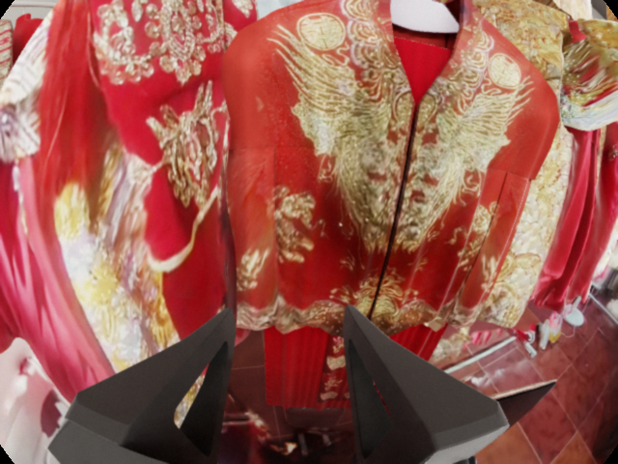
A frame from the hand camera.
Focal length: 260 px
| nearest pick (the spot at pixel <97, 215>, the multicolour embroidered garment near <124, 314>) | the spot at pixel <97, 215> |
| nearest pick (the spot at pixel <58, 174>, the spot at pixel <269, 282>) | the spot at pixel <58, 174> |
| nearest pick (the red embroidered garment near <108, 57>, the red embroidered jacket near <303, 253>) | the red embroidered garment |
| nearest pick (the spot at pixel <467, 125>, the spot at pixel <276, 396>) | the spot at pixel <467, 125> |
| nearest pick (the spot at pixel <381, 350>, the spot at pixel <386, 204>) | the spot at pixel <381, 350> |
